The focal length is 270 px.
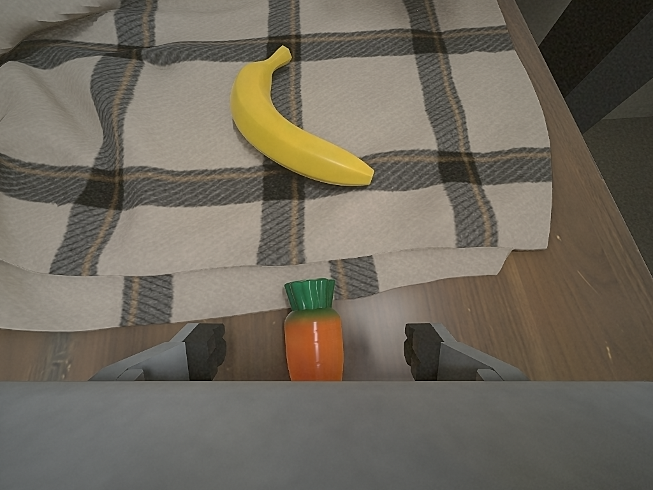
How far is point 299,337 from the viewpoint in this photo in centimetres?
16.9

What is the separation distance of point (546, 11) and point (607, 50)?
0.691m

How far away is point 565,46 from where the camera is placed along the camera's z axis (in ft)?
1.667

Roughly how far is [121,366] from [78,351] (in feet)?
0.554

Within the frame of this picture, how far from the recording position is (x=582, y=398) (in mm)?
63

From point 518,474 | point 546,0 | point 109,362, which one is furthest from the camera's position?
point 546,0

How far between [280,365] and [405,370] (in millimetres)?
90

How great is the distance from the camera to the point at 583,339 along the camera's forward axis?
20.6 cm

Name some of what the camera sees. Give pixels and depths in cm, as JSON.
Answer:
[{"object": "yellow toy banana", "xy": [333, 168], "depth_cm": 21.4}, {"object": "orange toy carrot", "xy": [310, 304], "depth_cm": 17.7}]

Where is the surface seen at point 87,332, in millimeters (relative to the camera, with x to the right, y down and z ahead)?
(-180, 66, 206)

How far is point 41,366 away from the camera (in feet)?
0.648

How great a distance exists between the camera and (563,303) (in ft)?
0.705

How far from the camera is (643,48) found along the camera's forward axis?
43.8cm

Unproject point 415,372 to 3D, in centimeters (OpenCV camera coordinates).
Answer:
(3.5, 5.0, 10.6)

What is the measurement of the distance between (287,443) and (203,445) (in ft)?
0.053

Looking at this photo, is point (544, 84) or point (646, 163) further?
point (646, 163)

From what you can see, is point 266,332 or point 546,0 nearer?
point 266,332

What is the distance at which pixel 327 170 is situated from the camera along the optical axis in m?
0.216
